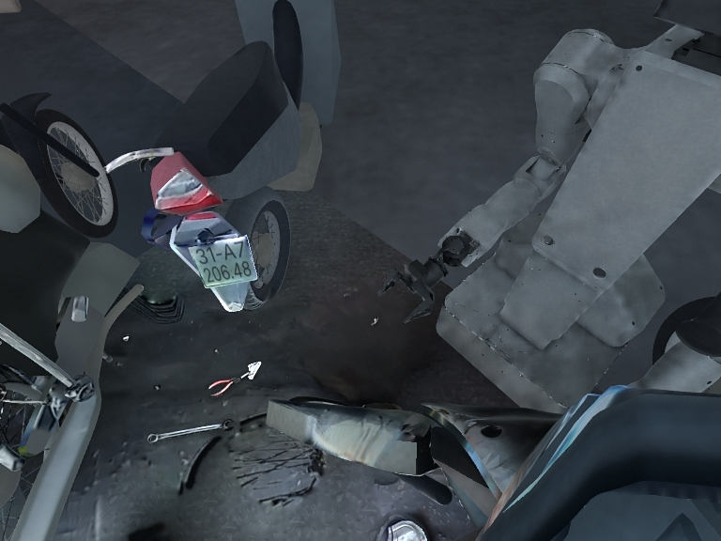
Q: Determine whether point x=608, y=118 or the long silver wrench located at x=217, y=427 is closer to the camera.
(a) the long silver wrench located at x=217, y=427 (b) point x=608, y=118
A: b
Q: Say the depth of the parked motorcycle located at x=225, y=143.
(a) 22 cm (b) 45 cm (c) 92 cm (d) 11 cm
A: c
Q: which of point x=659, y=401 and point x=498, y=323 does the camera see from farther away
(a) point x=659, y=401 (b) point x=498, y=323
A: b
